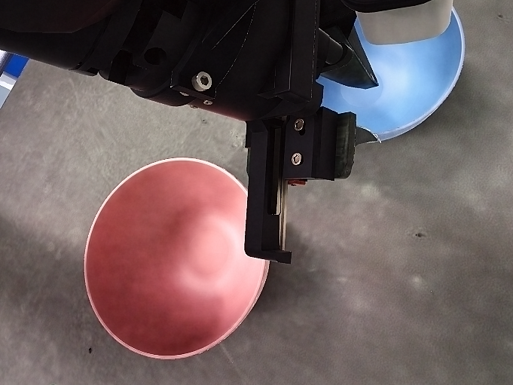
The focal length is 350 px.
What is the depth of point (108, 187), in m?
0.36
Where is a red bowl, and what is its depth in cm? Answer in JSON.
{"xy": [164, 301], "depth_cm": 30.4}
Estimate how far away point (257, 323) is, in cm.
30.6
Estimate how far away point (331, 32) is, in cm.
16.5
